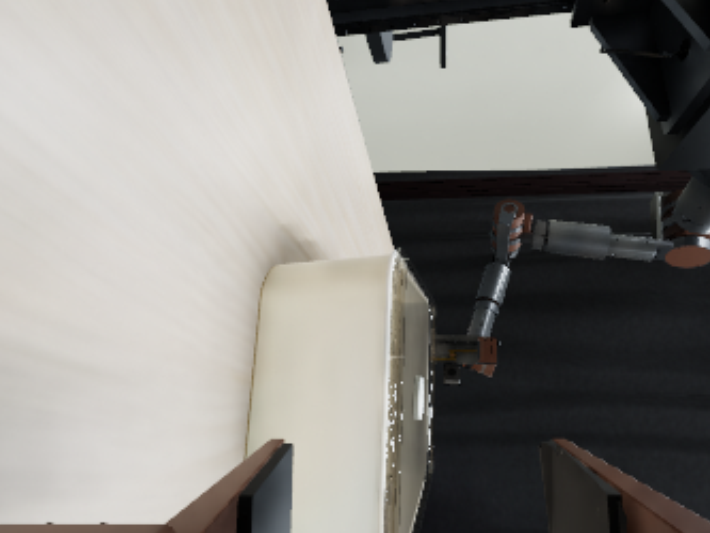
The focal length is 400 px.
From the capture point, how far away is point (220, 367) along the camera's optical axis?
0.199 meters

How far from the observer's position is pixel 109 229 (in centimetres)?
13.9

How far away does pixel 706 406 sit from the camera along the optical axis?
1308 millimetres

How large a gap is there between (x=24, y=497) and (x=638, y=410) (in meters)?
1.743

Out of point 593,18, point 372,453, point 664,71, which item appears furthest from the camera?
point 593,18

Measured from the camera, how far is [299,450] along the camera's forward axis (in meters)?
0.210

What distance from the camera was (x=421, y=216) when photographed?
2.005 m

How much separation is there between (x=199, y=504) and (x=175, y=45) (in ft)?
0.553

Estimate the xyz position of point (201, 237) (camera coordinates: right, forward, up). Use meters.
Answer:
(-0.067, 0.185, 0.013)

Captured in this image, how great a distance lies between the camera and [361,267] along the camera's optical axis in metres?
0.223

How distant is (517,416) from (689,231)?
0.969 m

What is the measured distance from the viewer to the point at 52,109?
121mm

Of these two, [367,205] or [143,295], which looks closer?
[143,295]

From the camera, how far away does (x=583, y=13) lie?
58.1 centimetres

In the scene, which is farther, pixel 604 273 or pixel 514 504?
pixel 604 273

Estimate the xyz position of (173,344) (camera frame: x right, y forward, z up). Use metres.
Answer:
(-0.072, 0.168, -0.032)

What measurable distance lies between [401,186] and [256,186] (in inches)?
61.69
